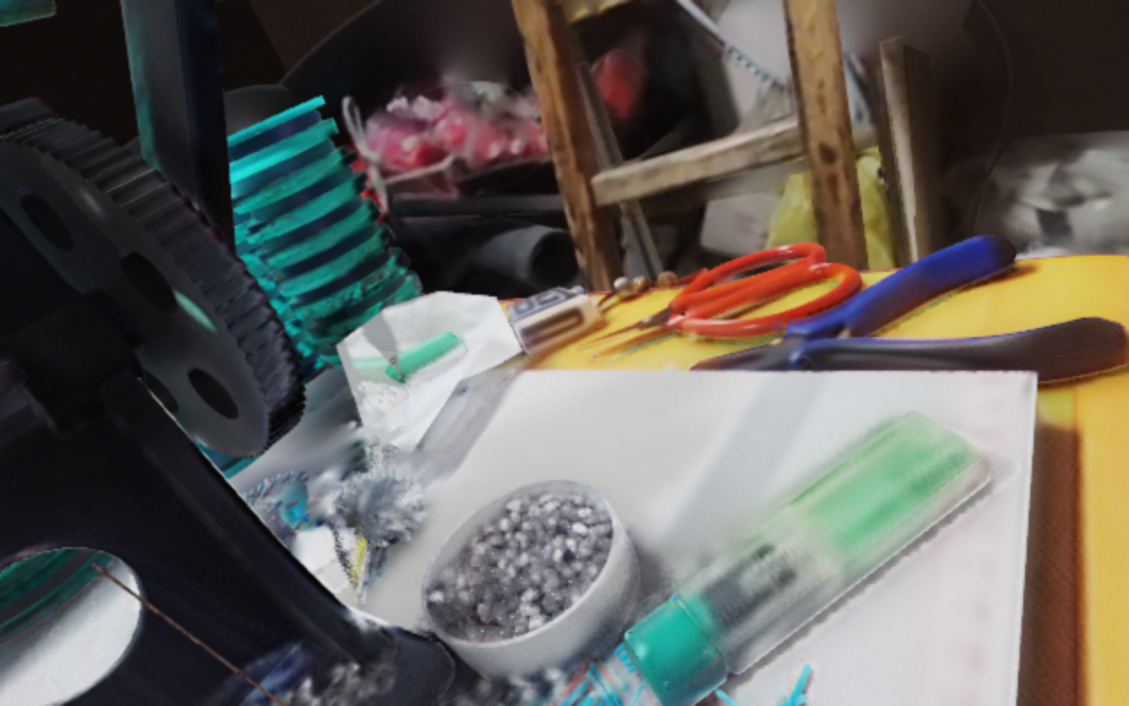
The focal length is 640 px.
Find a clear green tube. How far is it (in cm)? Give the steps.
Pixel: (745, 599)
Edge pixels: (644, 681), (962, 436)
Size in the image = sqrt((962 - 644)^2 + (681 - 436)^2) = 401 px
Real size: about 8.6 cm
Distance = focal length * real size / size in the image = 640 * 8.6 / 401 = 13.7 cm
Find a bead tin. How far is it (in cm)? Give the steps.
Pixel: (611, 595)
Edge pixels: (460, 657), (612, 505)
Size in the image = sqrt((612 - 460)^2 + (657 - 505)^2) = 215 px
Real size: about 4.9 cm
Distance = focal length * real size / size in the image = 640 * 4.9 / 215 = 14.6 cm
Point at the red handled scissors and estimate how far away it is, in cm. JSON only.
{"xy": [702, 295], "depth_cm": 28.8}
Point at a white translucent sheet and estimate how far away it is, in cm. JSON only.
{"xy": [473, 316], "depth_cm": 31.5}
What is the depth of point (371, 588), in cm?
18.8
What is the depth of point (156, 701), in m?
0.141
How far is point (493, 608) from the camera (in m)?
0.148
